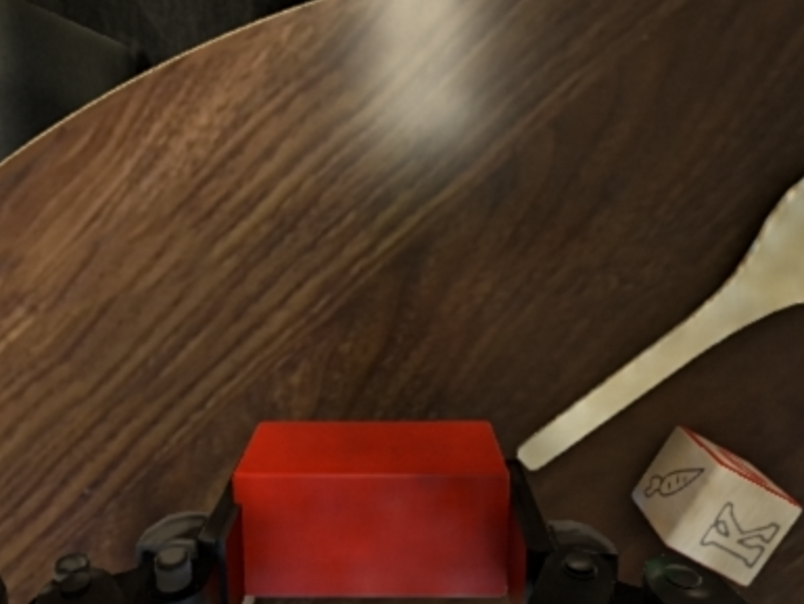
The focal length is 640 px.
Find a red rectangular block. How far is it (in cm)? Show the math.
Pixel: (397, 477)
Edge pixels: (242, 508), (507, 508)
Size in pixels = 507 − 242 = 265 px
Real size ≈ 5.7 cm
Depth = focal length × real size / size in pixels = 640 × 5.7 / 265 = 13.8 cm
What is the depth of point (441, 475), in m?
0.136
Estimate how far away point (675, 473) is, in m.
0.202
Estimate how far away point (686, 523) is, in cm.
18.9
